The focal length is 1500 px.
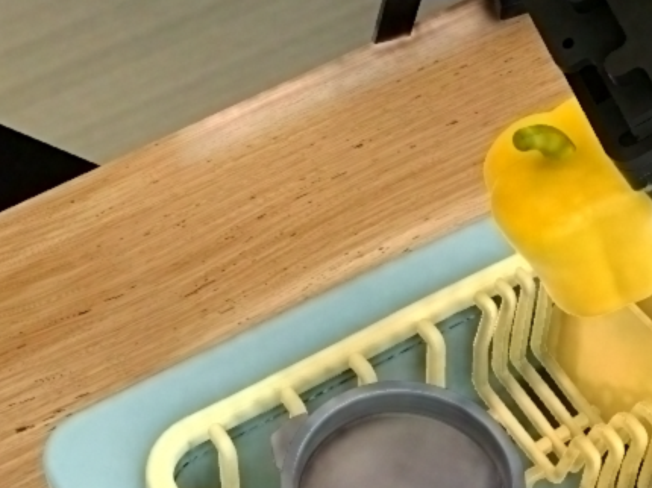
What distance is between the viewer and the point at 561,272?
16.27 inches

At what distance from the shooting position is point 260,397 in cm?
45.9

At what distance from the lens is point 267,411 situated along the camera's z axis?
0.466 m

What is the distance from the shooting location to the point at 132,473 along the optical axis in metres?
0.451

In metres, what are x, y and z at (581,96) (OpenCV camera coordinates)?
(0.055, -0.032, 0.327)

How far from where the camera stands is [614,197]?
39.6 cm

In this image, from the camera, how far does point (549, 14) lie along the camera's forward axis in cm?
32.3

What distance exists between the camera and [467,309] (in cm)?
49.1

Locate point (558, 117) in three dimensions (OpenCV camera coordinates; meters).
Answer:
(0.064, -0.035, 0.417)

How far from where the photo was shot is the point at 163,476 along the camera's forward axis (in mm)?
441

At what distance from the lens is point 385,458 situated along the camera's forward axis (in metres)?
0.427
